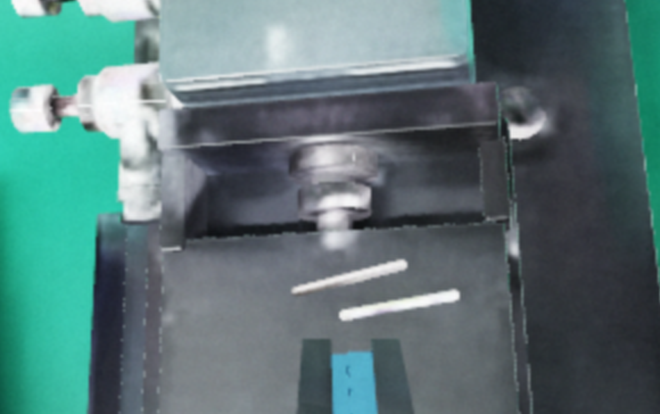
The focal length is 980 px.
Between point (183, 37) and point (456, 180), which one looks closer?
point (183, 37)

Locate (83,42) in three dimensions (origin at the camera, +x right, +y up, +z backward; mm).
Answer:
(-97, 65, -380)

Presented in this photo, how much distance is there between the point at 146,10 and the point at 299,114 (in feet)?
0.185

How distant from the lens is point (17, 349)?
1.165 feet

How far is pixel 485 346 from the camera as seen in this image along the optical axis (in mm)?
203

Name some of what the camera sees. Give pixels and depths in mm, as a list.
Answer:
- stray pin (324,283): 209 mm

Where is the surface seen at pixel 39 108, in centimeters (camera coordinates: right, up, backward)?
(-7.1, 2.4, -23.9)

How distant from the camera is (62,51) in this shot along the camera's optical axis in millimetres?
381

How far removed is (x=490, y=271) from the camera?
20.6 cm

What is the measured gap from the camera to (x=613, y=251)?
274 millimetres

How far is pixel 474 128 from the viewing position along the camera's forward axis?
20.8 cm

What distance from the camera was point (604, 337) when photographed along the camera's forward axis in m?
0.269

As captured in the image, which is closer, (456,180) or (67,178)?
(456,180)

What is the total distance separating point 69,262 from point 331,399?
0.859 ft

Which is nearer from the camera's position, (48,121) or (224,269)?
(224,269)

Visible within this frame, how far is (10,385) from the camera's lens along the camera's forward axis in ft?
1.156

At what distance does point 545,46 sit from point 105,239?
148 mm

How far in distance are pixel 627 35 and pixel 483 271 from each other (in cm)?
11.7
